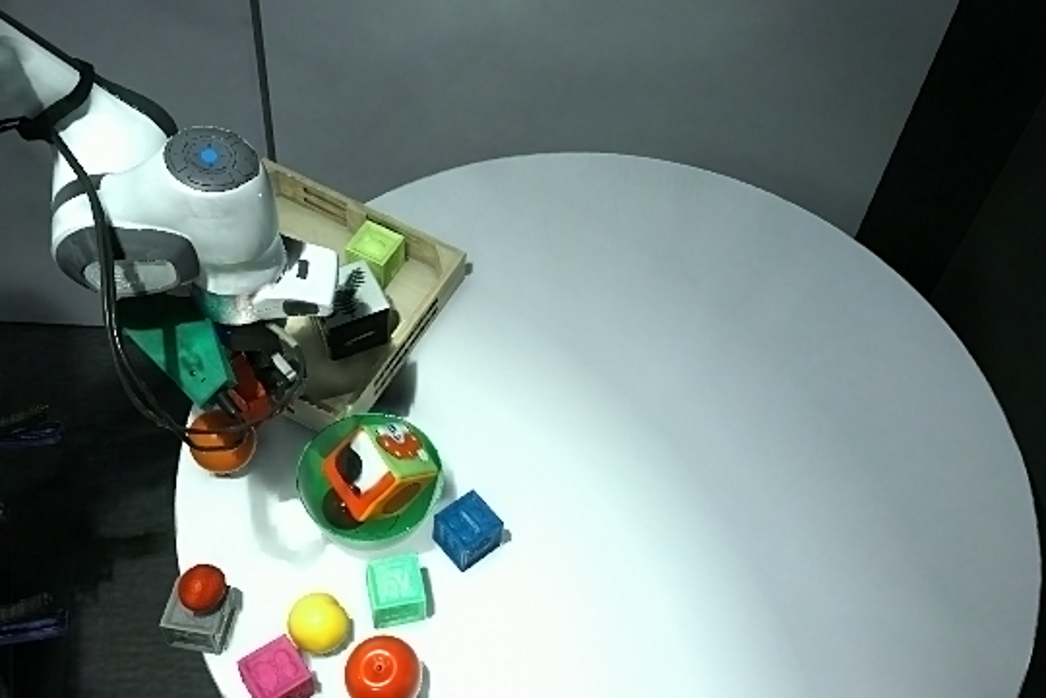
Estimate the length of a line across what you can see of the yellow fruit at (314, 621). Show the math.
Physical size ≈ 6.0 cm
Edges: (296, 602), (338, 645)
Size in the image = √((338 − 296)² + (645 − 602)²) = 60 px
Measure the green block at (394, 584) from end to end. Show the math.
Physical size ≈ 7.5 cm
Edges: (389, 556), (402, 624)
Size in the image = √((402 − 389)² + (624 − 556)²) = 69 px
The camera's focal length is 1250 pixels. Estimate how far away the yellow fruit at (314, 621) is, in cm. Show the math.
Distance from the camera = focal length × physical size / size in the image = 1250 × 6.0 / 60 = 125.0 cm
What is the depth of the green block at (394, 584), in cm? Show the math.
Distance from the camera = focal length × physical size / size in the image = 1250 × 7.5 / 69 = 135.9 cm
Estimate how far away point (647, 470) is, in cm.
146.7
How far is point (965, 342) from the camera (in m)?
2.131
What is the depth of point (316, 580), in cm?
133.0
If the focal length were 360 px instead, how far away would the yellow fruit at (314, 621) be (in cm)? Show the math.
Distance from the camera = focal length × physical size / size in the image = 360 × 6.0 / 60 = 36.0 cm
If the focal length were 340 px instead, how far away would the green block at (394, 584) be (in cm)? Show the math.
Distance from the camera = focal length × physical size / size in the image = 340 × 7.5 / 69 = 37.0 cm
